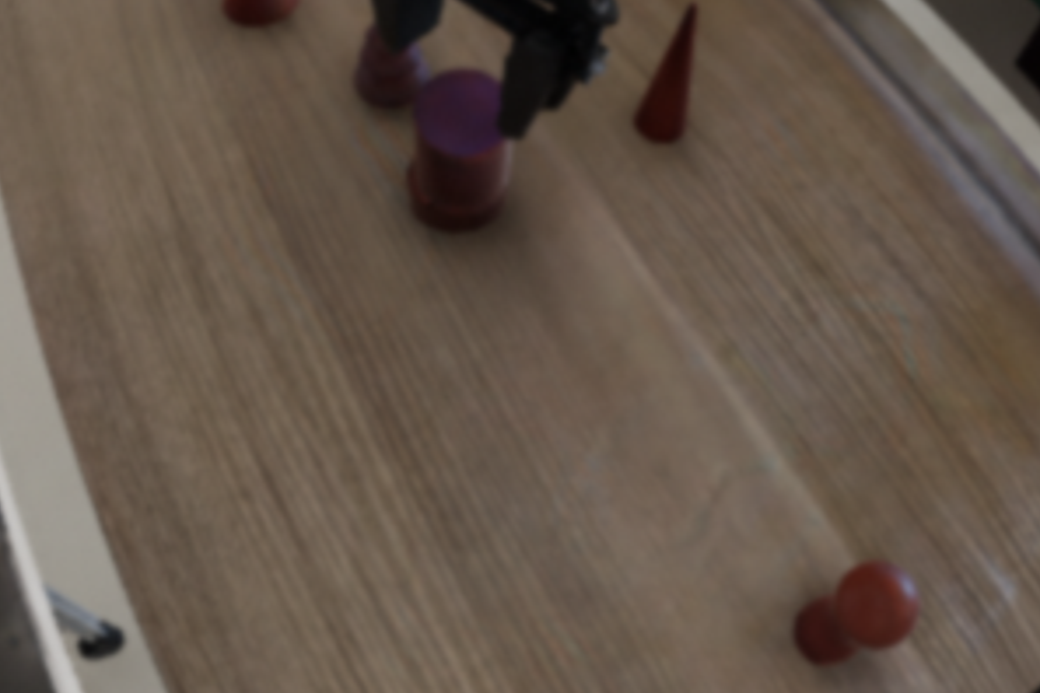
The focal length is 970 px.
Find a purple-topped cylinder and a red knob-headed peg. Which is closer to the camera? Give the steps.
Purple-topped cylinder: at (456, 176), depth: about 35.1 cm
Red knob-headed peg: at (845, 614), depth: about 27.5 cm
Depths: 27.5 < 35.1
Closer: red knob-headed peg
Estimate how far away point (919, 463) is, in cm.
35.7
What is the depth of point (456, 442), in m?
0.34
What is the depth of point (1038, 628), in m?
0.33
